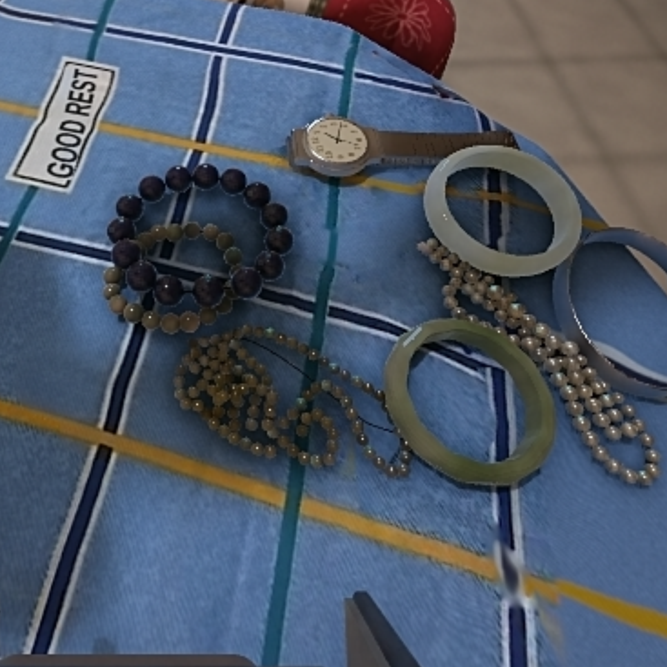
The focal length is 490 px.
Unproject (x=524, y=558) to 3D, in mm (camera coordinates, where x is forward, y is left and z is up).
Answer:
(223, -58, -75)

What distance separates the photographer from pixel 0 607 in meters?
0.17

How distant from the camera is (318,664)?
0.19 metres

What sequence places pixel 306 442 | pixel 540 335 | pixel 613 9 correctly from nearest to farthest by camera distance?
pixel 306 442
pixel 540 335
pixel 613 9

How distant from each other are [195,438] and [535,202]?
213 millimetres

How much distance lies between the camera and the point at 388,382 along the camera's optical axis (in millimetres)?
222

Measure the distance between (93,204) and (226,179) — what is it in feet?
0.24

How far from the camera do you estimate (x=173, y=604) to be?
18.3 cm

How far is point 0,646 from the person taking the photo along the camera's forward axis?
16.3 cm

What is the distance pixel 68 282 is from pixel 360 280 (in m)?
0.14

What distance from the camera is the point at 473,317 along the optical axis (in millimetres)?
246

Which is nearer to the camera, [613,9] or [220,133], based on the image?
[220,133]

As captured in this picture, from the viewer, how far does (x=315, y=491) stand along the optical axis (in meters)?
0.21

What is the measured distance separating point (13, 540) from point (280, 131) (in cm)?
23.5

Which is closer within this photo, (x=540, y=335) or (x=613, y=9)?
(x=540, y=335)

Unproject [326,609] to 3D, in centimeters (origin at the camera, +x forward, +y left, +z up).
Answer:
(19.8, 1.1, -9.1)

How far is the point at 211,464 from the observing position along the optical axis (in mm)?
201
